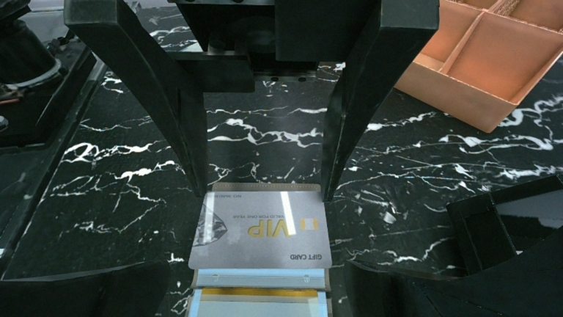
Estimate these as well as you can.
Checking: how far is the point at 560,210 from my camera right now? 16.7 centimetres
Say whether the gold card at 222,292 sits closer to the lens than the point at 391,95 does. yes
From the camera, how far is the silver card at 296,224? 16.1 centimetres
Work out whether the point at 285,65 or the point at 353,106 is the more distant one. the point at 285,65
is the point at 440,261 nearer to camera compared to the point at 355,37 no
